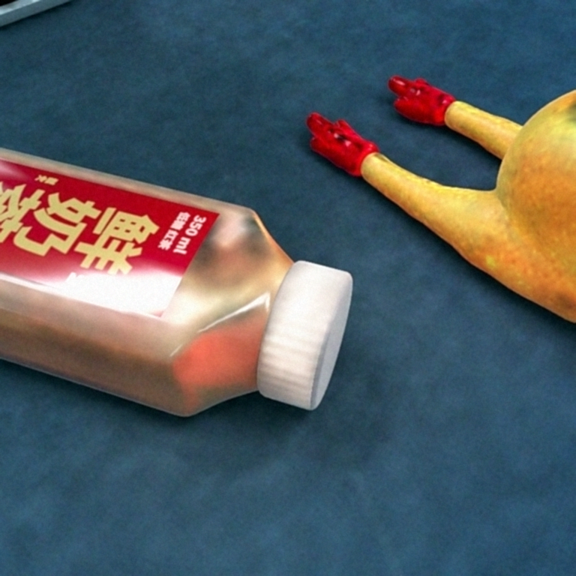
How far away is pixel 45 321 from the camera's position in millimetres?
166

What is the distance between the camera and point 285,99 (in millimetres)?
288

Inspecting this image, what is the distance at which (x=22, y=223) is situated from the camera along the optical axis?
0.594 feet

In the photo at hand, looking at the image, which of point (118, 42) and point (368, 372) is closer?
point (368, 372)

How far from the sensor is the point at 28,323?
167 mm

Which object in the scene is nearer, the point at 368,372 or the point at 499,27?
the point at 368,372

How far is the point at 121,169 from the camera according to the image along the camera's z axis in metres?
0.26

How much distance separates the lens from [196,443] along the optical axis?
183 mm

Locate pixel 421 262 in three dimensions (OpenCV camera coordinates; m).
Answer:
(0.048, -0.009, 0.226)

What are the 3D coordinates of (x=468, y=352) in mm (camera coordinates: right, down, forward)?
(59, 21, 203)

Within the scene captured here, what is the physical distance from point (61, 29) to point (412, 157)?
0.20 m

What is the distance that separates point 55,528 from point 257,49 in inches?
9.46

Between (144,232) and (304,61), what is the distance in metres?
0.17

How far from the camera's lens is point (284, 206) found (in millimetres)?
244

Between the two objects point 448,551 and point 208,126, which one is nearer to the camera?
point 448,551

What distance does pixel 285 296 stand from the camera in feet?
0.54

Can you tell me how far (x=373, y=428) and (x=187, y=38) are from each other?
0.23 meters
